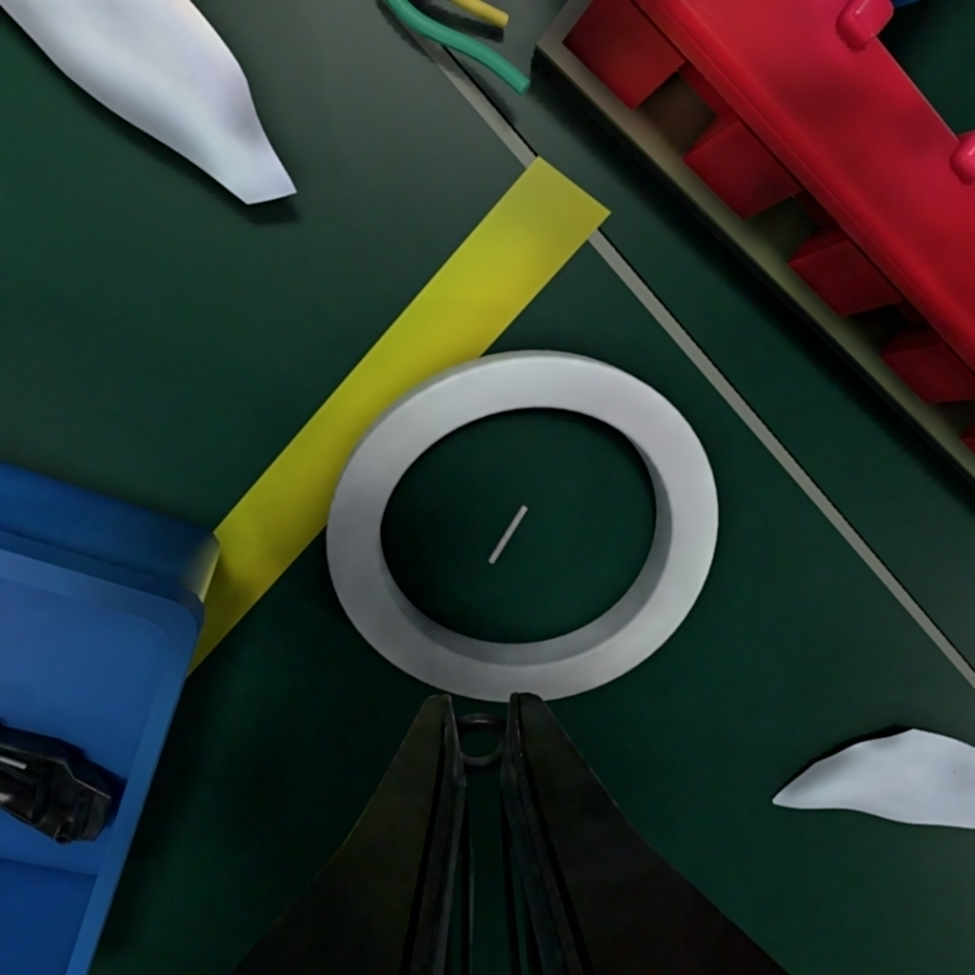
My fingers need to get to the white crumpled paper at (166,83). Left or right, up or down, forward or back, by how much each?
I'd say 5.8 cm left, 8.8 cm up and 8.5 cm forward.
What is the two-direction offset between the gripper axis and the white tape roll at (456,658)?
Aligning the claw with the white tape roll at (456,658) in the end effector's frame takes 0.3 cm left and 5.0 cm down.
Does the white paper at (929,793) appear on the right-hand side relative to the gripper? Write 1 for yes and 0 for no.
1
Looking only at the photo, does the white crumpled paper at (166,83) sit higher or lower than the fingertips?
In the photo, the white crumpled paper at (166,83) appears higher than the fingertips.
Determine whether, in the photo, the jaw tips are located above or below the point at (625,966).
The jaw tips appear above the point at (625,966) in the photo.
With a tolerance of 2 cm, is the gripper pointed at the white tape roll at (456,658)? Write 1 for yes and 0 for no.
0
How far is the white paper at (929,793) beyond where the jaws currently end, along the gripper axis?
Around 8.8 cm to go.
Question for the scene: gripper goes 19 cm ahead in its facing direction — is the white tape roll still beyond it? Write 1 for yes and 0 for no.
0
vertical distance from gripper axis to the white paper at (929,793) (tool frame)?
Target offset 12.5 cm down.
